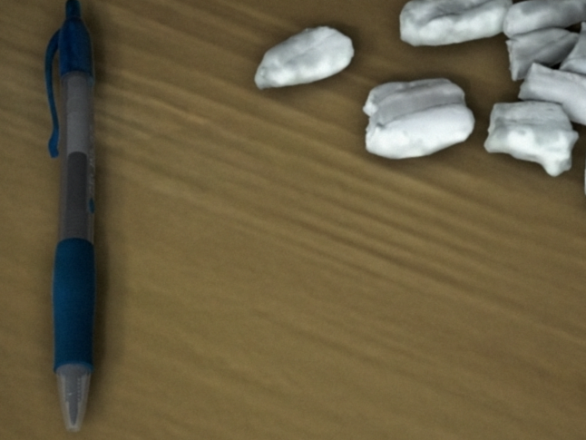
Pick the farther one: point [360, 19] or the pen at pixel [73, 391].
point [360, 19]
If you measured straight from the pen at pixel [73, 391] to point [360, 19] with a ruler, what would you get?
~15 centimeters
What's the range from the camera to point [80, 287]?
~41 centimeters
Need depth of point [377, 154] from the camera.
~44 centimeters
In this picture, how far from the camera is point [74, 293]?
~41 centimeters
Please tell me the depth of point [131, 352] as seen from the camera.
~41 centimeters
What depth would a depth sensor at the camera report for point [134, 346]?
~41 centimeters
